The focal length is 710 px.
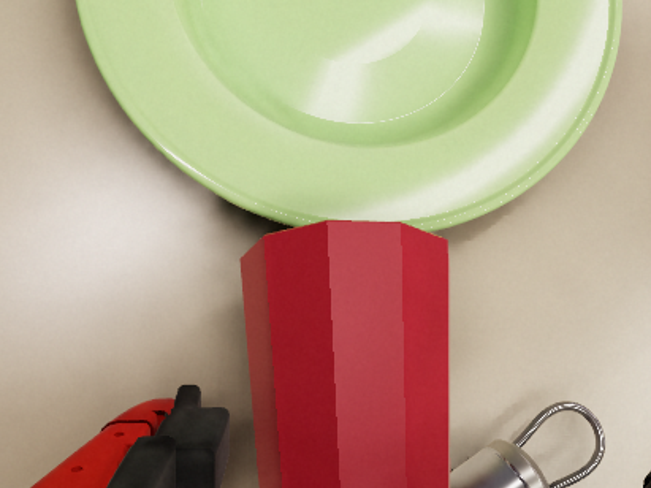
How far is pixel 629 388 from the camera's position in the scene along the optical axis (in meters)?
0.171

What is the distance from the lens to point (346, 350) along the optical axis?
0.389ft

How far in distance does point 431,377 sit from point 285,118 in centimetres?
7.0

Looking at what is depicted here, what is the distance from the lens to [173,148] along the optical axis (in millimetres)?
143

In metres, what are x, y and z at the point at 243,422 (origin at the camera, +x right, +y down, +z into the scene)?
(-0.018, 0.037, 0.155)

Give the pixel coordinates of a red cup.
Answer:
(384, 319)

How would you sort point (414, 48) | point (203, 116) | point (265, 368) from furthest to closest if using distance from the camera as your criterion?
point (414, 48), point (203, 116), point (265, 368)

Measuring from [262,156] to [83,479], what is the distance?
7.1 centimetres

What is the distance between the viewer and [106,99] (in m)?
0.159

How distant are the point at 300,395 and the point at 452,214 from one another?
0.177 feet

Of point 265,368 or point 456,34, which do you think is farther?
point 456,34

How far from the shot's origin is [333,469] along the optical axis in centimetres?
11.4

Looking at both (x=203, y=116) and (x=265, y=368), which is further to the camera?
(x=203, y=116)

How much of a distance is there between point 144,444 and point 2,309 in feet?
0.195

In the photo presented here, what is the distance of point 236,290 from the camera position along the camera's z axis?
0.159 metres

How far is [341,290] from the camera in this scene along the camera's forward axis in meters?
0.121

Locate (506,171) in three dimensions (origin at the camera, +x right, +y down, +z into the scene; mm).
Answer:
(39, -16, 156)

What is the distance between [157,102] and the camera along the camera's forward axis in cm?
14.5
